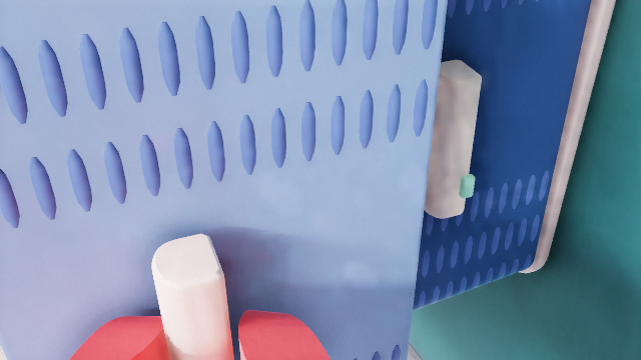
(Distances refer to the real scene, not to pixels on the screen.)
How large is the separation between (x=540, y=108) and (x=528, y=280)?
0.229 ft

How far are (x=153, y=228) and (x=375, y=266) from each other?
4.0cm

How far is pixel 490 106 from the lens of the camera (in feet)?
0.514

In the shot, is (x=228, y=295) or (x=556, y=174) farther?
(x=556, y=174)

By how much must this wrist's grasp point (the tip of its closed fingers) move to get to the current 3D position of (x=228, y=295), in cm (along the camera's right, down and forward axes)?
(-0.7, -0.4, 0.4)

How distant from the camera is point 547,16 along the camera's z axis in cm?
15.0

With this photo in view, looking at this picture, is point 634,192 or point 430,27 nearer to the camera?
point 430,27

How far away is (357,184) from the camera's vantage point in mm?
104

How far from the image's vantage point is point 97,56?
7.7 cm

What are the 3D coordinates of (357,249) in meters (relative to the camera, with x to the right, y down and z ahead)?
(0.006, 0.011, 0.112)

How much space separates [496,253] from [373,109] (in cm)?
10.4

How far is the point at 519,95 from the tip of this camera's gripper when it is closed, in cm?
8.8

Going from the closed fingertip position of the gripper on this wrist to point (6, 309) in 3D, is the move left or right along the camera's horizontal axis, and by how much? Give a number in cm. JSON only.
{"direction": "left", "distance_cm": 3.5}

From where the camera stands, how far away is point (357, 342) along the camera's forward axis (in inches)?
4.94

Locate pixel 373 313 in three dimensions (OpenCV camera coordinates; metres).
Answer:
(0.009, 0.024, 0.123)

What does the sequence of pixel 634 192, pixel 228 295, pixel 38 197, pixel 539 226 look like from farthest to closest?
pixel 539 226, pixel 634 192, pixel 228 295, pixel 38 197

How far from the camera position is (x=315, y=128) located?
9.5cm

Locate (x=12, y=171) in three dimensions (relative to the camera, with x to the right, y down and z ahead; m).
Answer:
(-0.037, -0.001, 0.081)

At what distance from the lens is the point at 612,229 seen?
171mm

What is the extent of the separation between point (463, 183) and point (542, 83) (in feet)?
0.112

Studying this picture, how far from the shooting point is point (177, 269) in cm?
8.7

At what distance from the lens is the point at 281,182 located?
3.85 inches

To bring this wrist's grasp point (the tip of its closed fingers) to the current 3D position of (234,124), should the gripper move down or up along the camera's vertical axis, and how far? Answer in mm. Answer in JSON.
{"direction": "up", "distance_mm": 29}

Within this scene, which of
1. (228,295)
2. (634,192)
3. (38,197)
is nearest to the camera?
(38,197)

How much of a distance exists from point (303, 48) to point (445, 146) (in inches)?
2.47

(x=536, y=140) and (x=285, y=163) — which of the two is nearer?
(x=285, y=163)

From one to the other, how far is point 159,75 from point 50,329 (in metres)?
0.042
